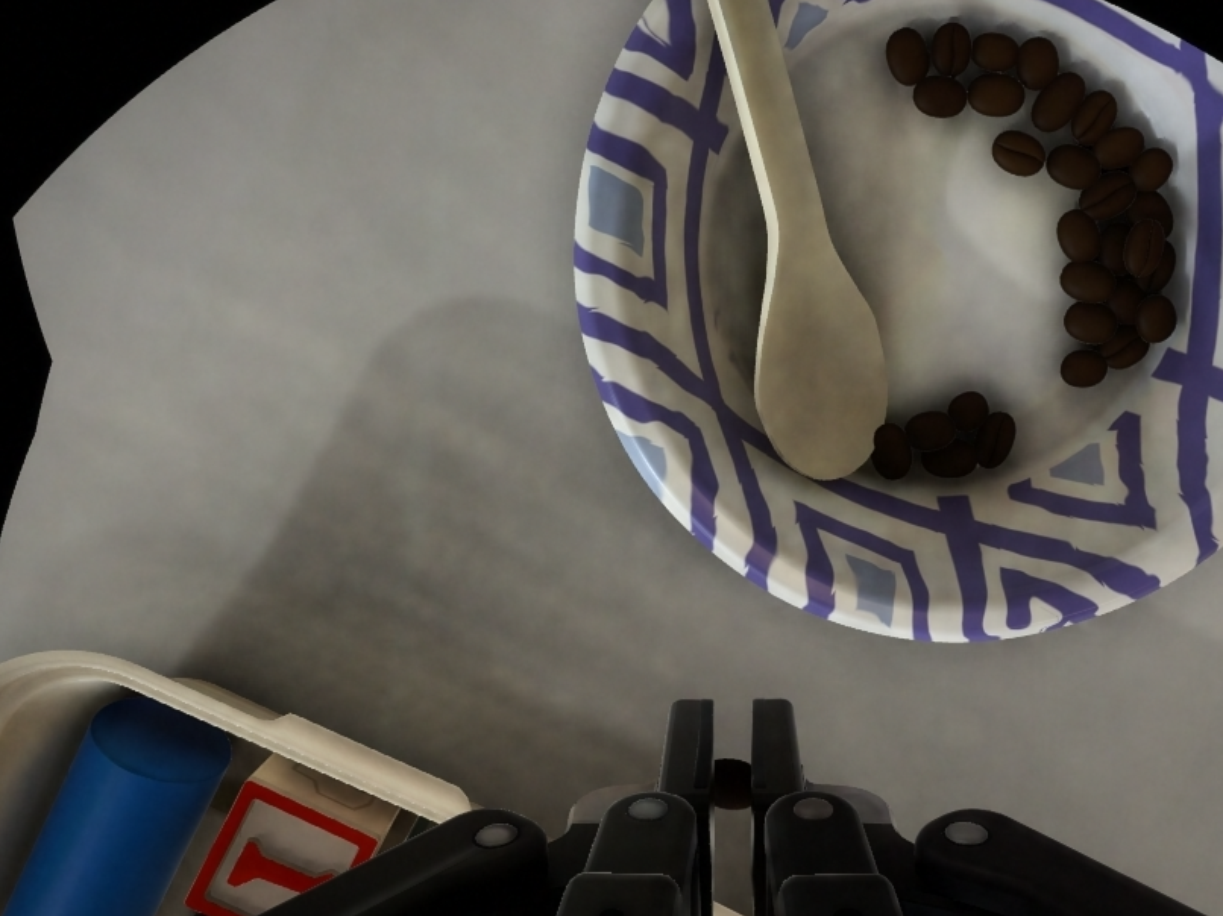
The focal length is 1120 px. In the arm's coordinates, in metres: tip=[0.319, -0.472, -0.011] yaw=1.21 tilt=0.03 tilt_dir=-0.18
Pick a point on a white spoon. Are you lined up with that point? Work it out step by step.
White spoon: pixel (818, 379)
Where the gripper would land: (728, 609)
Gap right in the image ≈ 0.019 m
Gap up in the image ≈ 0.054 m
Image right, in the arm's axes = (cos(yaw), sin(yaw)) = (cos(1.21), sin(1.21)) = (0.353, 0.936)
Image up, in the arm's axes = (-sin(yaw), cos(yaw)) = (-0.936, 0.353)
Move = gap right × image right + gap up × image up = 0.019 × (0.353, 0.936) + 0.054 × (-0.936, 0.353) = (-0.044, 0.037) m
Target = tip + move = (0.319, -0.472) + (-0.044, 0.037) = (0.275, -0.435) m
Distance to move = √((-0.044)² + 0.037²) = 0.057 m
Lined up (within 0.02 m)? 0.057 ≥ 0.02, so no
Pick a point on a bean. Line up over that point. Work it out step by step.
Bean: pixel (1002, 96)
Where the gripper would land: (728, 609)
Gap right in the image ≈ 0.056 m
Gap up in the image ≈ 0.112 m
Image right, in the arm's axes = (cos(yaw), sin(yaw)) = (cos(1.21), sin(1.21)) = (0.353, 0.936)
Image up, in the arm's axes = (-sin(yaw), cos(yaw)) = (-0.936, 0.353)
Move = gap right × image right + gap up × image up = 0.056 × (0.353, 0.936) + 0.112 × (-0.936, 0.353) = (-0.085, 0.092) m
Target = tip + move = (0.319, -0.472) + (-0.085, 0.092) = (0.234, -0.380) m
Distance to move = √((-0.085)² + 0.092²) = 0.125 m
Already lined up (within 0.02 m)? 0.125 ≥ 0.02, so no
